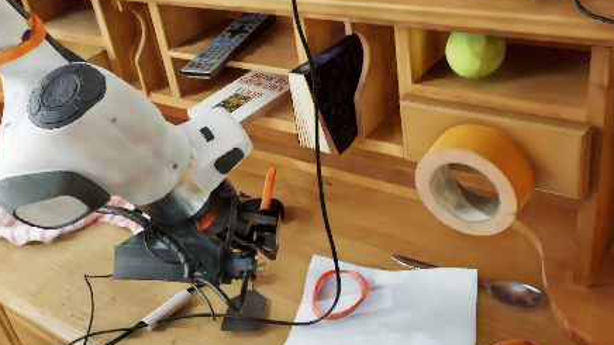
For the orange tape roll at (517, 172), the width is 4 in.
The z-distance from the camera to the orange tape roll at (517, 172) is 28 in.
